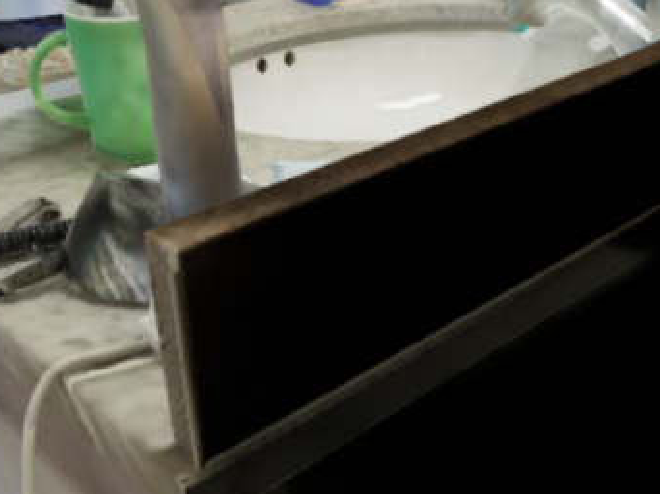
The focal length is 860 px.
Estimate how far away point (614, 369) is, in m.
0.52
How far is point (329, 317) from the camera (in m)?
0.31
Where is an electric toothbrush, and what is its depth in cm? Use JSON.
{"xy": [168, 29], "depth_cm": 28.7}
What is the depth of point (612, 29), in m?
0.55
